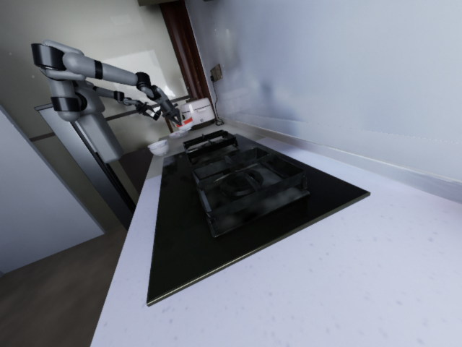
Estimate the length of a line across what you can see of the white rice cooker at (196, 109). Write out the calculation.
Real span ≈ 26.4 cm
Opposite edges: (192, 98), (202, 127)
Apparent span = √((202 − 192)² + (127 − 98)²) = 31 px
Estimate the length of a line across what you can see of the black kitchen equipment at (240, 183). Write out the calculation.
Real span ≈ 21.8 cm
Opposite edges: (202, 200), (290, 162)
Apparent span = √((290 − 202)² + (200 − 162)²) = 96 px
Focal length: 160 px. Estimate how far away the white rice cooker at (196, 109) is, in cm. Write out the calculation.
Distance from the camera = focal length × real span ÷ apparent span = 160 × 26.4 ÷ 31 = 136.3 cm
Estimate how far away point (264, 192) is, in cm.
31.7
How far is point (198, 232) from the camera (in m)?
0.339
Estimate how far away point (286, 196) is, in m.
0.365
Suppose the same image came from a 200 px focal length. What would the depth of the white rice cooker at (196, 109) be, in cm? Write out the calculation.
Distance from the camera = focal length × real span ÷ apparent span = 200 × 26.4 ÷ 31 = 170.3 cm
